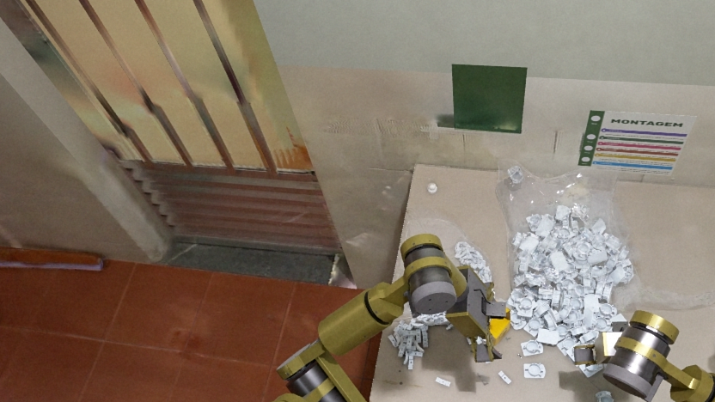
Can you measure the surface at x=131, y=76 to the surface at x=165, y=198 in m? No need to be exact. Digits only. Answer: 0.7
Check which of the surface at x=71, y=313 and the surface at x=520, y=31 is farther from the camera. Answer: surface at x=71, y=313
Is it the case that the surface at x=131, y=76 lies farther from the camera than the surface at x=478, y=137? Answer: yes
how far away is the surface at x=93, y=228 from the camera in this shot
Report lengths in m. No need to be exact. Digits only. Answer: 2.4
In this picture, how far from the camera is the surface at x=215, y=228 in m? No need to be exact. Digits only. Answer: 2.5
Distance of the surface at x=215, y=228 relative to the surface at x=478, y=137 in m? No need to be exact. Digits only. Answer: 1.3
What is the direct line distance between the surface at x=93, y=228 and the surface at x=520, y=31 in m? No need to be exact. Digits only. Answer: 1.8
